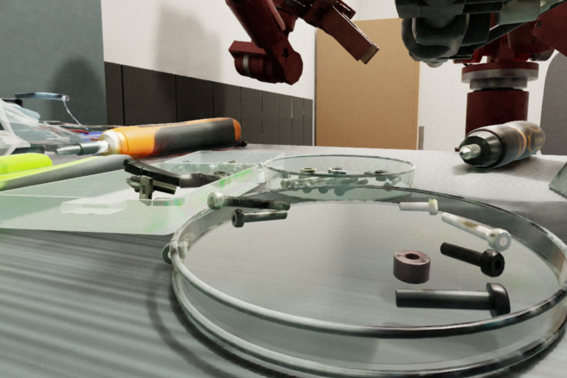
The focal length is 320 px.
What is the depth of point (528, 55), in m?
0.55
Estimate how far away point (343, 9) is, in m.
0.39
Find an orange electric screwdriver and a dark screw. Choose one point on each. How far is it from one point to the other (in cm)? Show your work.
Orange electric screwdriver: at (220, 136), depth ≈ 32.5 cm
Dark screw: at (237, 216), depth ≈ 9.0 cm
Difference in the image plane ≈ 9.0 cm
Depth difference = 32.5 - 9.0 = 23.5 cm
Straight-line distance = sqrt(difference in the image plane^2 + depth difference^2) = sqrt(9.0^2 + 23.5^2) = 25.2 cm
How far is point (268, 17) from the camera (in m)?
0.54
